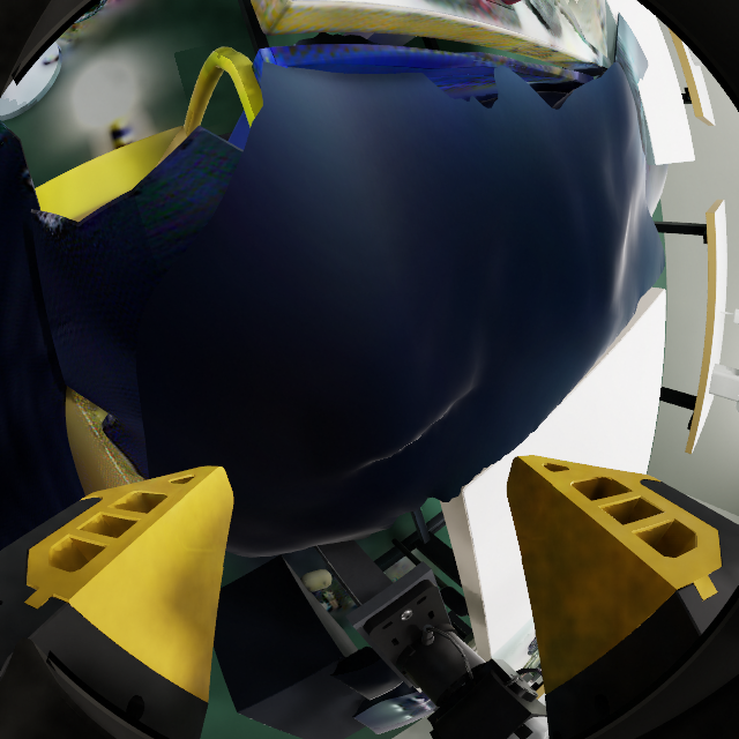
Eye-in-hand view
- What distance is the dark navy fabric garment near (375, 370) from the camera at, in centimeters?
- About 18.5 centimeters from the camera.
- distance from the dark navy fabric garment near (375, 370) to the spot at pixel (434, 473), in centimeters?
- 10.5 centimeters or so.
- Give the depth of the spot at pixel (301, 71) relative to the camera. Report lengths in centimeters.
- 19.5 centimeters or so.
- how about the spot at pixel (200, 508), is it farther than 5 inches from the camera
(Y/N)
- N
